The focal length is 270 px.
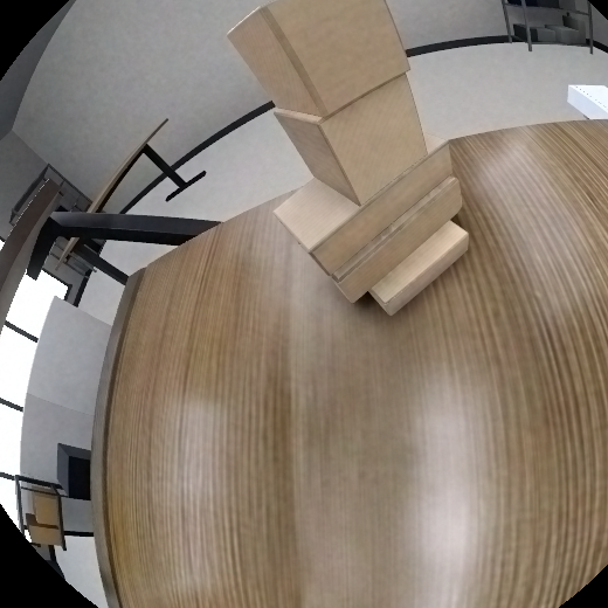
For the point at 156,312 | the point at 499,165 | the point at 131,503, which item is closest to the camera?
the point at 499,165

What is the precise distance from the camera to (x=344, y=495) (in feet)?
0.249

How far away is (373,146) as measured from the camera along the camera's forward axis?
60mm

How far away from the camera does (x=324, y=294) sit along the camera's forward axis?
11.7 cm

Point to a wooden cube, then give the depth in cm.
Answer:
[363, 136], 5.7 cm

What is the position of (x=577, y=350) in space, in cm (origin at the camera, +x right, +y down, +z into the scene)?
(8.9, 1.7, 5.5)

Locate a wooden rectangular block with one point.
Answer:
[430,214]

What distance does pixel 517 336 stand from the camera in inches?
2.73

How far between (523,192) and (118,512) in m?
0.318

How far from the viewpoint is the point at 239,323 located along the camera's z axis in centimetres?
13.5

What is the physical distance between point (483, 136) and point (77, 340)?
6.214ft

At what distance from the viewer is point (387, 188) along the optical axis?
0.071 meters

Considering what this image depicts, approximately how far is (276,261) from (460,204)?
0.094m

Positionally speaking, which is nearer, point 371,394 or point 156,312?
point 371,394

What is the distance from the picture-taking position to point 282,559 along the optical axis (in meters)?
0.072

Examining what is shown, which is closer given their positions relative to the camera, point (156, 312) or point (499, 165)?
point (499, 165)

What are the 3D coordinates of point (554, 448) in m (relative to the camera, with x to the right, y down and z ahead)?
(0.075, 0.046, 0.048)

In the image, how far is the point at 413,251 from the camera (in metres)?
0.092

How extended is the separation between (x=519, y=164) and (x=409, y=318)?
0.338 feet
